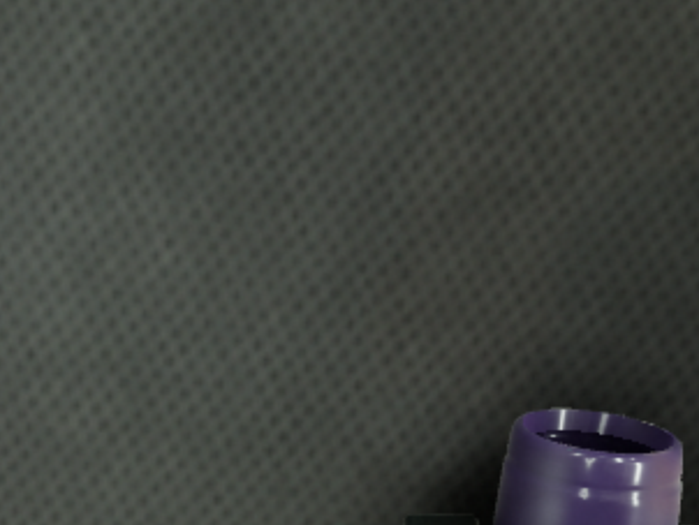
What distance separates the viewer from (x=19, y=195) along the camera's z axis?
16.8cm

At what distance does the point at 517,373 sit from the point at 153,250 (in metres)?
0.038

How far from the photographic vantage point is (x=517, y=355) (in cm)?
17.4

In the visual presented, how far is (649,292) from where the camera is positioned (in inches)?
6.79

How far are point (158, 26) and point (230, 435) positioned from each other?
4.1 centimetres

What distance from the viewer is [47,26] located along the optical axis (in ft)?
0.536

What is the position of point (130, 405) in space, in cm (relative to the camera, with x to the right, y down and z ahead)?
(-2.2, 1.4, 17.3)

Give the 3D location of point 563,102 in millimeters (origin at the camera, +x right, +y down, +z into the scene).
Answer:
(20, -15, 167)

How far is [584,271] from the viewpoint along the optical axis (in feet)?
0.563

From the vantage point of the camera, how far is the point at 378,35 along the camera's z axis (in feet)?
0.540

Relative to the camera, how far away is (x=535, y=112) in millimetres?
167

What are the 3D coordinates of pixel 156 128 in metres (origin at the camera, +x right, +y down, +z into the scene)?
(-0.018, -0.013, 0.166)

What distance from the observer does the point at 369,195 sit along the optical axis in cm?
16.9

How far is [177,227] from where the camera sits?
6.64 inches
